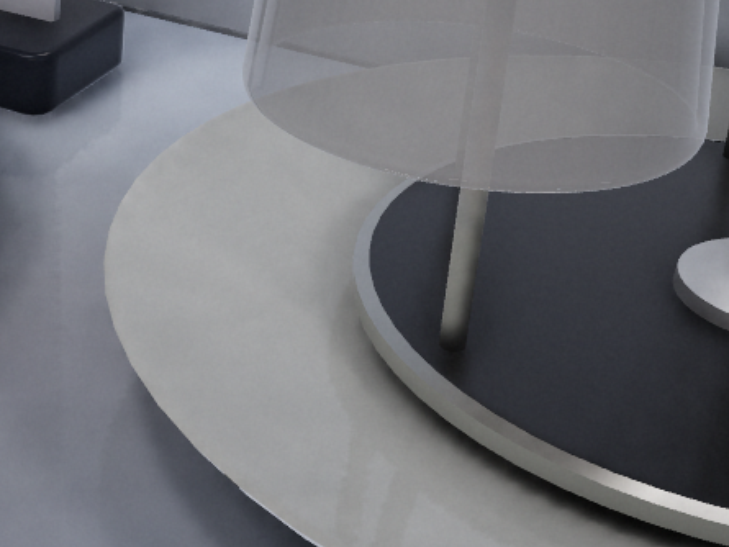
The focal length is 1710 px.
**Question:** Say the depth of pixel [449, 279]. In millimetres, please.
**Answer:** Roughly 318 millimeters.

**Question:** Can you measure pixel [728, 500] to pixel [662, 285] (millimetres)?
**Answer:** 79 millimeters or so.

**Question:** Hey, which is nearer the camera, pixel [412, 492] or pixel [565, 257]?
**Answer:** Pixel [412, 492].

**Question:** Which of pixel [728, 500] or pixel [92, 392] is the shorter distance from the camera?
**Answer:** The closer one is pixel [728, 500].

**Question:** What distance is pixel [662, 285] from the camera at (millimetres)?
**Answer:** 358 millimeters or so.

**Question:** What's the range from the camera to pixel [182, 439] (millimetres)?
**Answer:** Estimated at 333 millimeters.

**Question:** Distance from pixel [449, 279] to pixel [565, 257] (millimetres)?
**Answer:** About 54 millimeters.

**Question:** What distance is there between pixel [92, 392] and pixel [412, 492] (millimetres)?
**Answer:** About 85 millimeters apart.

